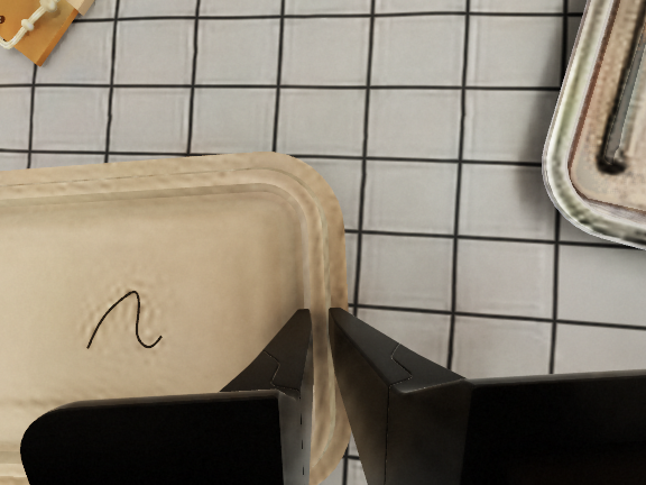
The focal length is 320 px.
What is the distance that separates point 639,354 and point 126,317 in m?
0.227

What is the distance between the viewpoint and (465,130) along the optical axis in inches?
6.57

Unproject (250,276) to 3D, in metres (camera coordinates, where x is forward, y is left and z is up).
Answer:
(0.106, 0.025, -0.012)

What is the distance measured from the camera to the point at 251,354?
10.5 centimetres

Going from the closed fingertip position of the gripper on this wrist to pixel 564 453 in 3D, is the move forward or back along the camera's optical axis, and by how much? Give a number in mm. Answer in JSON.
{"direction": "back", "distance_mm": 71}

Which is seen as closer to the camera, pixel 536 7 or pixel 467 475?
pixel 467 475

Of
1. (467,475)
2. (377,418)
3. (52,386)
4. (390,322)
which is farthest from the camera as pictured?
(390,322)

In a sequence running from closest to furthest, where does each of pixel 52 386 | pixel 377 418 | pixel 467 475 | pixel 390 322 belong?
1. pixel 467 475
2. pixel 377 418
3. pixel 52 386
4. pixel 390 322

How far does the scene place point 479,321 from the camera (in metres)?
0.163

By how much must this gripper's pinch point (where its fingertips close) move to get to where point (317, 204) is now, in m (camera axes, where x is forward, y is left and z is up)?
(0.002, 0.000, 0.041)

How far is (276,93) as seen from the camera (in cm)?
16.9

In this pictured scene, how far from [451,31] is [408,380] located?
17.8 cm

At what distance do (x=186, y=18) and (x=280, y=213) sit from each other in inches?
5.59

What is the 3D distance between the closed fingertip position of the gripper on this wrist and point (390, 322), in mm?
65

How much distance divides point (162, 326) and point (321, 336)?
0.183 feet

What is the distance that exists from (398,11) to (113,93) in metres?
0.161

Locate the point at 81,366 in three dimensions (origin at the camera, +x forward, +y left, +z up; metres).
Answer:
(0.107, 0.087, -0.044)

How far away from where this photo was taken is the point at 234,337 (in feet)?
0.349

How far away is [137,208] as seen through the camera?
11.3cm

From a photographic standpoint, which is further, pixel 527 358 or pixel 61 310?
pixel 527 358

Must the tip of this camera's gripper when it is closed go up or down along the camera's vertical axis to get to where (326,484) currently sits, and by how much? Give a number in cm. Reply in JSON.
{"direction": "down", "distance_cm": 9.5}

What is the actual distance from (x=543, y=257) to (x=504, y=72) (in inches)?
3.73

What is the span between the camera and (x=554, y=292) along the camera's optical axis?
0.164 metres

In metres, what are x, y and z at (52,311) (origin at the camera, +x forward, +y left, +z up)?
(0.108, 0.099, -0.025)

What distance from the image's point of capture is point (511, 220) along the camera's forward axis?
0.166 m

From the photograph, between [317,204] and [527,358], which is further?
[527,358]

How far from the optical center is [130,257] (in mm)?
108
